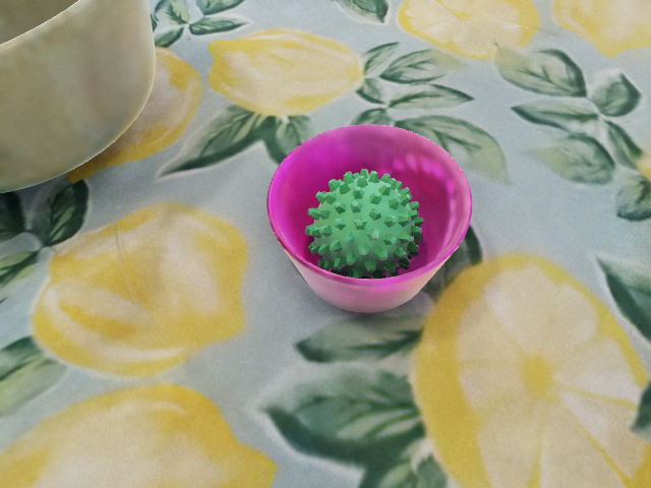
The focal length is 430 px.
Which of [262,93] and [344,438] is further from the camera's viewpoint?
[262,93]

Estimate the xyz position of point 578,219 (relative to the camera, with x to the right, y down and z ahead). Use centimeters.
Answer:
(9.2, -0.9, 15.6)

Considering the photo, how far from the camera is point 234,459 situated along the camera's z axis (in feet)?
0.378

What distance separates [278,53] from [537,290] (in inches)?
6.69

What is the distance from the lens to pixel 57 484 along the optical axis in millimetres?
118

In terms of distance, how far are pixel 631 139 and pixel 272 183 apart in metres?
0.152

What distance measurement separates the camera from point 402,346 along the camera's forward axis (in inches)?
5.26

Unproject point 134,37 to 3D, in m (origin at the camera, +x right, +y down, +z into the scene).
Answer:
(-0.070, -0.075, 0.156)

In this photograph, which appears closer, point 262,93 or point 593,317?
point 593,317

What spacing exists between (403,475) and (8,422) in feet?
0.366

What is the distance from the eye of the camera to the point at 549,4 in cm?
23.3

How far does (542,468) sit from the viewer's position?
0.372ft

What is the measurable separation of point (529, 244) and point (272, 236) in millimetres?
92

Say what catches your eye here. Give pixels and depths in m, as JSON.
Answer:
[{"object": "green spiky ball", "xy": [352, 246], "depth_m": 0.121}]

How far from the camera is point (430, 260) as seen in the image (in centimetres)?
14.2

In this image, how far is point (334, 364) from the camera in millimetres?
131

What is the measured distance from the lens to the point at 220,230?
0.162 m

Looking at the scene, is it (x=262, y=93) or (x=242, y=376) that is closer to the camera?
(x=242, y=376)
